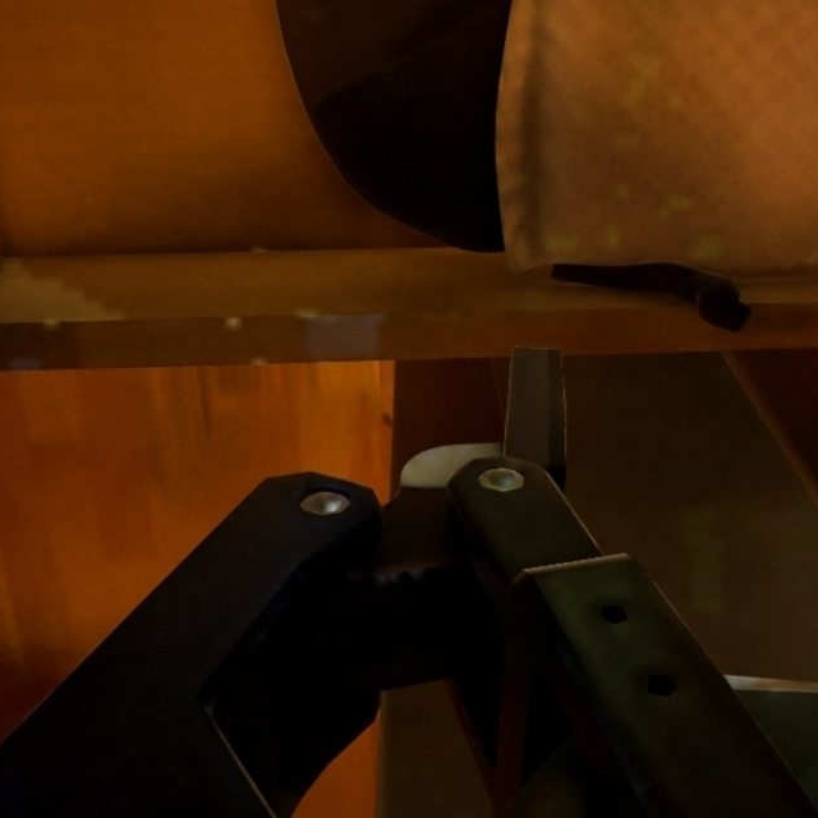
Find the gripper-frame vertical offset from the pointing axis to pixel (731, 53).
Up 1.5 centimeters.
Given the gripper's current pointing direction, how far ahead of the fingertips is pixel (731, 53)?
~23.1 centimeters.
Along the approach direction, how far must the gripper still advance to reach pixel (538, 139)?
~22.5 centimeters.
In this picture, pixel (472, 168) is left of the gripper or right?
Left.
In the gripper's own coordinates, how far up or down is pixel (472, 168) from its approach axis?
Down 2.4 centimeters.
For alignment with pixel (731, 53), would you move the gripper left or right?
Right.
